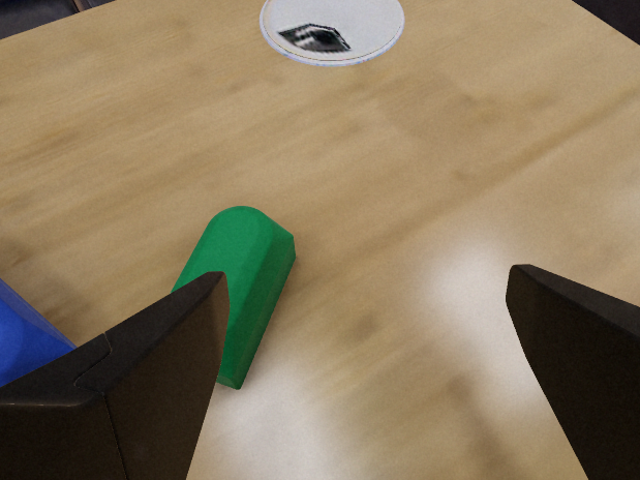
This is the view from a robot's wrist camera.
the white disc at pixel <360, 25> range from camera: 29.6 cm
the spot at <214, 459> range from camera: 17.4 cm
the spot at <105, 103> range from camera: 26.8 cm
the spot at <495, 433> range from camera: 17.7 cm
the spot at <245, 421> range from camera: 18.0 cm
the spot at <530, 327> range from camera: 9.7 cm
